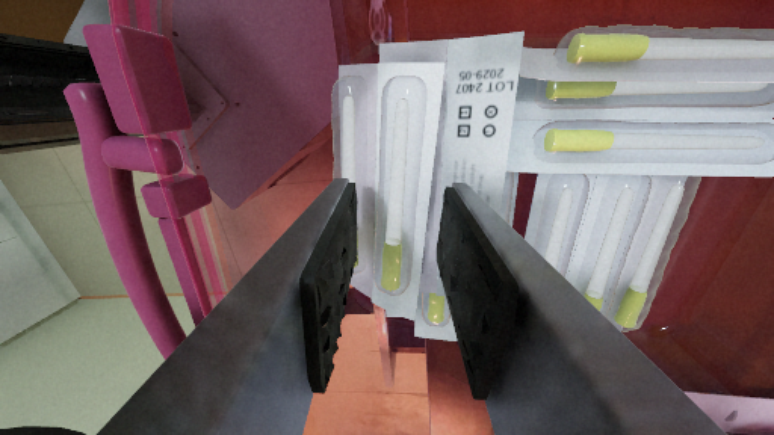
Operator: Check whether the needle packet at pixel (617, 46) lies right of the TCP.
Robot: Yes
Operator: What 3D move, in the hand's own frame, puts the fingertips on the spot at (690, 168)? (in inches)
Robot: It's 3.5 inches right, 0.5 inches up and 0.4 inches forward in the gripper's frame.
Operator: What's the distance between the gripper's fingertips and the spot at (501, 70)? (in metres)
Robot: Distance is 0.049 metres.
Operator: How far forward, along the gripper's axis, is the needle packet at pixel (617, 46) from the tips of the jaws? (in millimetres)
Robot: That'd be 9 millimetres.
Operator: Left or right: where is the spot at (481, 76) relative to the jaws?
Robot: Right.
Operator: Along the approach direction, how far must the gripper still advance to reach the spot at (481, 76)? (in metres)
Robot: About 0.010 metres, forward only.
